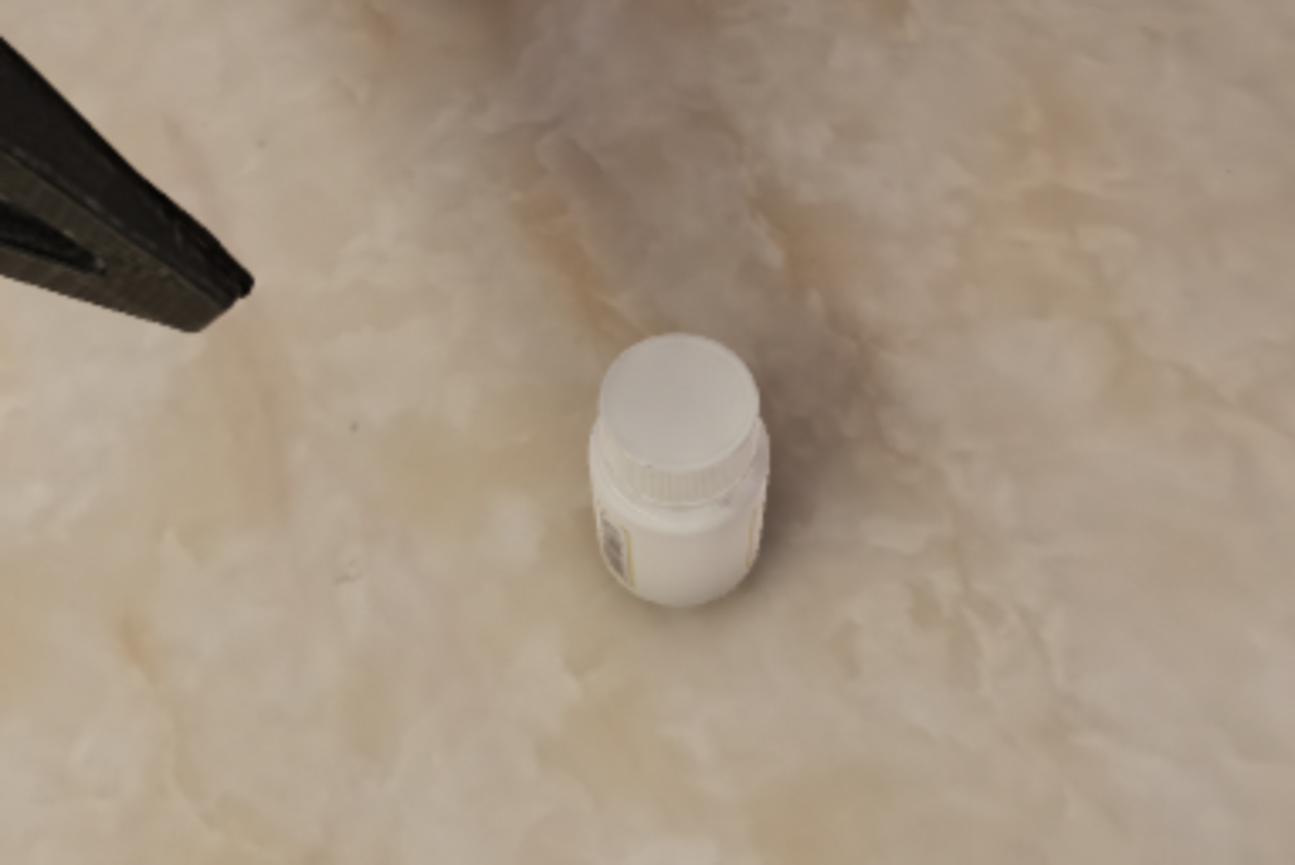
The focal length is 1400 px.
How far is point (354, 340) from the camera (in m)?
0.333
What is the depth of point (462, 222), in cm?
34.7
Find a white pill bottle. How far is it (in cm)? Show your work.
Location: (683, 544)
Edges: (596, 511), (762, 514)
Span in the image = sqrt((762 - 596)**2 + (514 - 511)**2) = 166 px
Physical span ~ 3.1 cm
Depth = focal length * physical span / span in the image = 1400 * 3.1 / 166 = 26.1 cm
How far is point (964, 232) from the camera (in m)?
0.328
